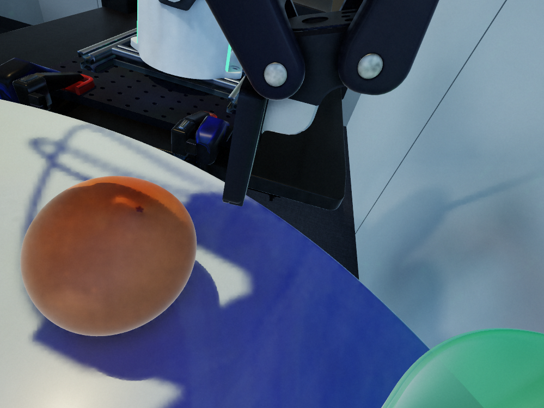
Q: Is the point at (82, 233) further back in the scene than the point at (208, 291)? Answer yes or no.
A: no
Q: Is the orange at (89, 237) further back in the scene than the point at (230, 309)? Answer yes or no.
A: no
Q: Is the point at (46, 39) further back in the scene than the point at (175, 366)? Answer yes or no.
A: yes
